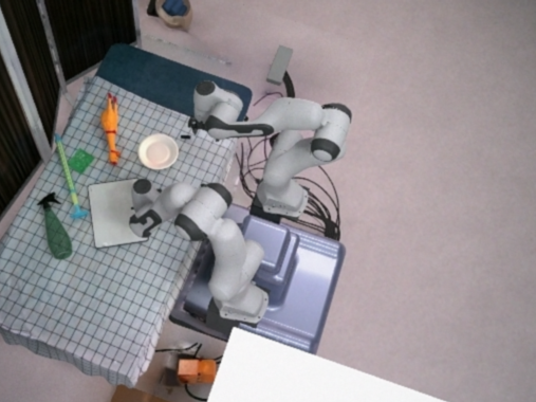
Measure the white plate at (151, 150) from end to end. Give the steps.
Actual span ≈ 17.1 cm
Endpoints: (144, 165), (171, 138)
Span in the image = √((171 − 144)² + (165 − 138)²) = 38 px
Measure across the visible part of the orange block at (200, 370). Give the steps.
Actual span ≈ 18.1 cm
Endpoints: (177, 370), (215, 370)
Span in the image = 215 − 177 = 38 px
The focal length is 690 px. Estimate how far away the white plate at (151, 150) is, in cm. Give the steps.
Depth = focal length × actual span ÷ span in the image = 690 × 17.1 ÷ 38 = 310.5 cm
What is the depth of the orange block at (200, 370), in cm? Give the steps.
Depth = focal length × actual span ÷ span in the image = 690 × 18.1 ÷ 38 = 328.7 cm
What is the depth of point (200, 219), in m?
2.212
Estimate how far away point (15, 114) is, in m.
3.191
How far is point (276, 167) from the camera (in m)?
2.617
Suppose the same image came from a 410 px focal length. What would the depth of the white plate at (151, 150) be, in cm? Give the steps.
Depth = focal length × actual span ÷ span in the image = 410 × 17.1 ÷ 38 = 184.5 cm
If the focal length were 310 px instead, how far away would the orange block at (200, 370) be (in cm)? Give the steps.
Depth = focal length × actual span ÷ span in the image = 310 × 18.1 ÷ 38 = 147.7 cm
